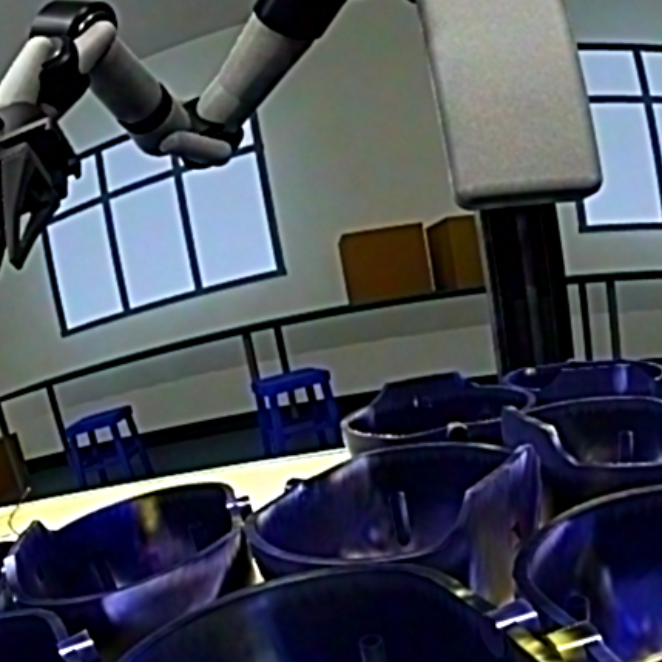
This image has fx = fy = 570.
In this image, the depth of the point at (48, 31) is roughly 437 millimeters.
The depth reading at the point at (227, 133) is 713 millimeters.
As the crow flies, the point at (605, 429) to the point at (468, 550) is 100 millimeters.
